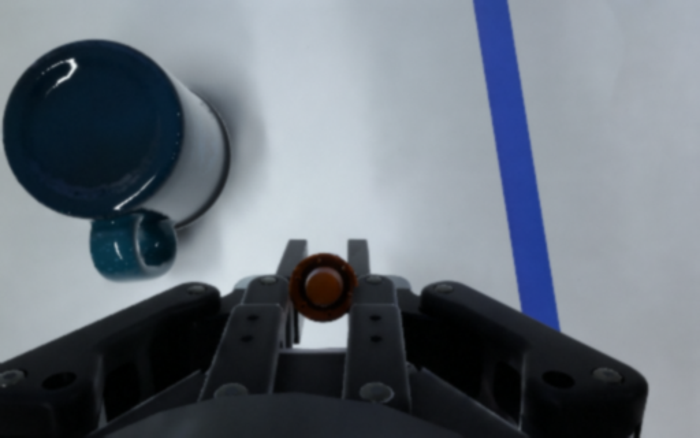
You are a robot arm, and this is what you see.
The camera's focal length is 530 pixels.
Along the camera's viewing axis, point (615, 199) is 36.4 centimetres out.
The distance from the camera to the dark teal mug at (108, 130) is 27.7 centimetres.
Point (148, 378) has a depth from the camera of 12.8 centimetres.
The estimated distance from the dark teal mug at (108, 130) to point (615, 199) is 32.1 centimetres.
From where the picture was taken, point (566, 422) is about 9.8 centimetres away.
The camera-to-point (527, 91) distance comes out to 36.8 centimetres.
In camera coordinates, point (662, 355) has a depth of 35.8 centimetres.
